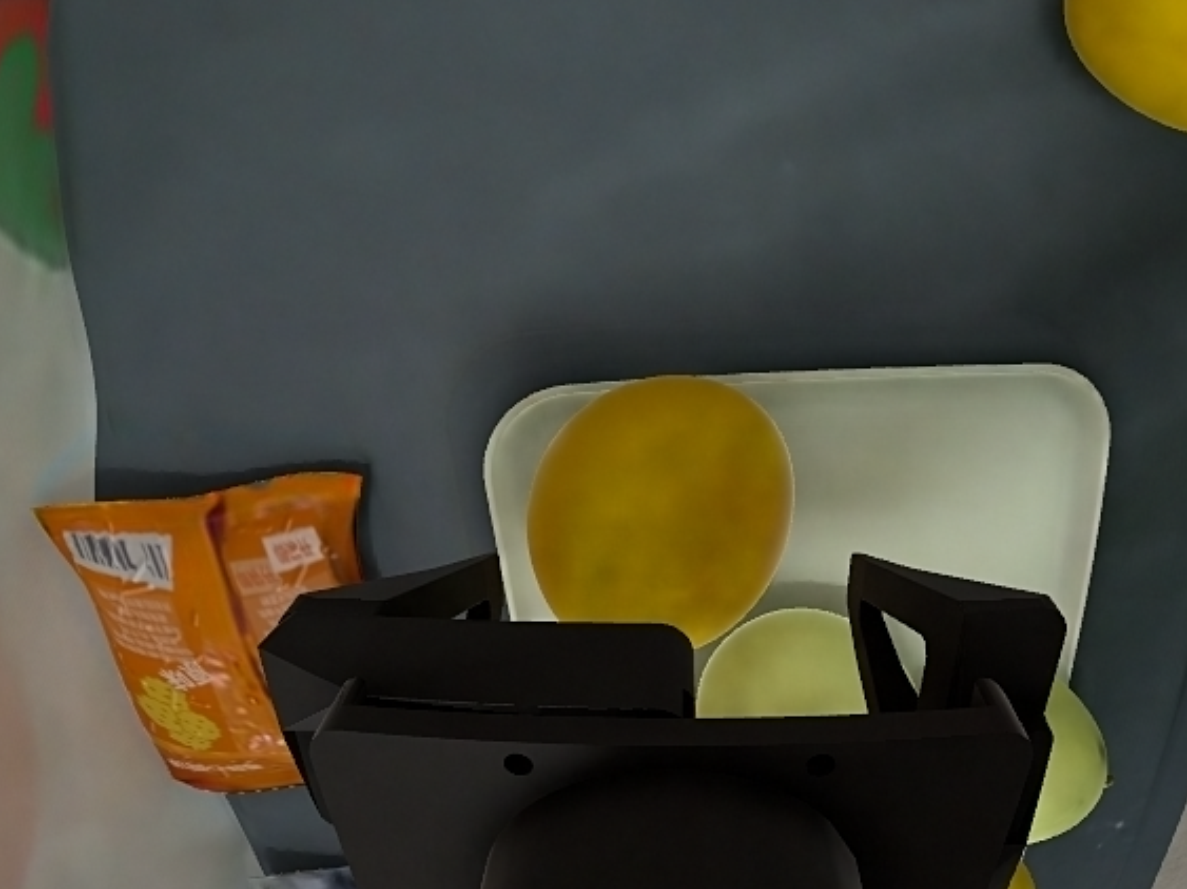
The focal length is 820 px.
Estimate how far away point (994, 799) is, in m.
0.106
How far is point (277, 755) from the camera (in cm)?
30.3
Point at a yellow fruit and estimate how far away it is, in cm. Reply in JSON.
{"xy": [698, 542], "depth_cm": 21.0}
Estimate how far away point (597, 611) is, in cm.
21.8
